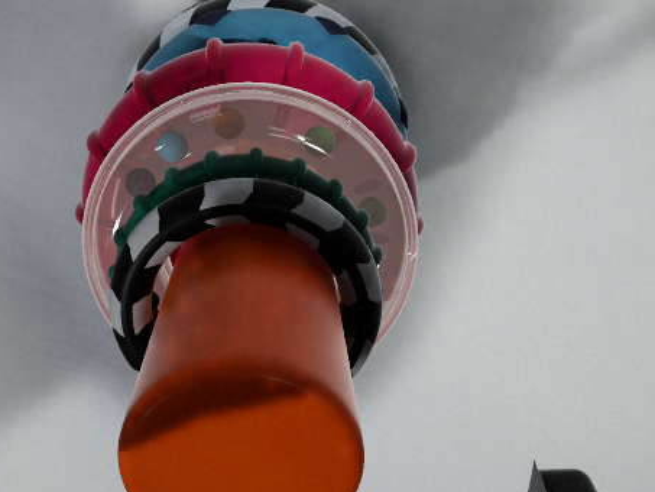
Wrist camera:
Input: teleop check: sideways distance from claw to the ring holder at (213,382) in cm? Reply in plain English.
Output: 0.5 cm to the left, roughly.
Input: teleop check: sideways distance from claw to the surface at (25,225) in cm? Reply in plain English.
Output: 10.1 cm to the left, roughly.
Input: teleop check: sideways distance from claw to the surface at (136,252) in cm? Reply in plain English.
Output: 2.5 cm to the left, roughly.
Input: What distance along the pointing axis separates the jaws from the ring holder in cm? Reply in plain English.
Output: Around 0.5 cm forward.
Input: Looking down the gripper's axis, how far ahead of the tips is the surface at (25,225) in cm? Reply in plain English.
Output: Estimated 19.6 cm.
